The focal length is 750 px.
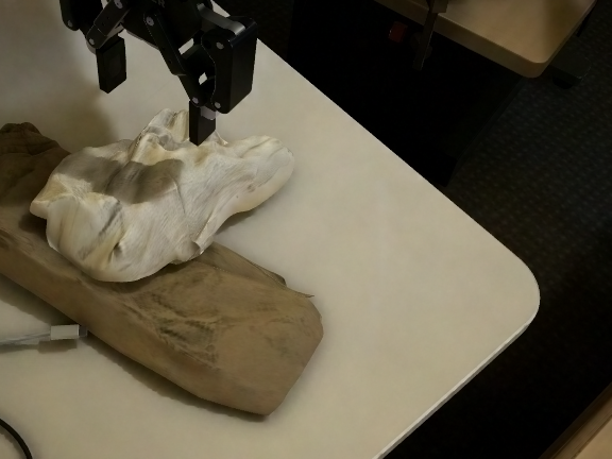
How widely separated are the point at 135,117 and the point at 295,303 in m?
0.255

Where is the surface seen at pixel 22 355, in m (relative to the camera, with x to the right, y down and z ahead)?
(-0.204, 0.091, 0.531)

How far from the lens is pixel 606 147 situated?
1921 mm

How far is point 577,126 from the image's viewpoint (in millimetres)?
1955

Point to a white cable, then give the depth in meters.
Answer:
[58,329], 0.523 meters

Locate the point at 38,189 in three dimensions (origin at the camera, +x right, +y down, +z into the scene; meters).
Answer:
(-0.203, -0.030, 0.561)

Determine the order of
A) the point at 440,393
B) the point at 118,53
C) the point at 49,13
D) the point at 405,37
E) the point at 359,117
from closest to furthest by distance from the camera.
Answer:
the point at 118,53 → the point at 440,393 → the point at 49,13 → the point at 359,117 → the point at 405,37

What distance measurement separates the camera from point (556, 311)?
1.591 metres

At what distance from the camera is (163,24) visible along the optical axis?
1.461 feet

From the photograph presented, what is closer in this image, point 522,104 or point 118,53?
point 118,53

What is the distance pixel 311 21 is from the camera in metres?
1.105

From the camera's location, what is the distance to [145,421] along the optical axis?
0.513m

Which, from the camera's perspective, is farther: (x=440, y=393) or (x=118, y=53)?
(x=440, y=393)

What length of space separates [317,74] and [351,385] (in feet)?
2.341

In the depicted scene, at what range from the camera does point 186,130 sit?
0.623 metres

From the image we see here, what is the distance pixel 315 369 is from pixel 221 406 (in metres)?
0.075

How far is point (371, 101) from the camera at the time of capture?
1611 millimetres

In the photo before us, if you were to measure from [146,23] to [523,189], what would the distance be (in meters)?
1.481
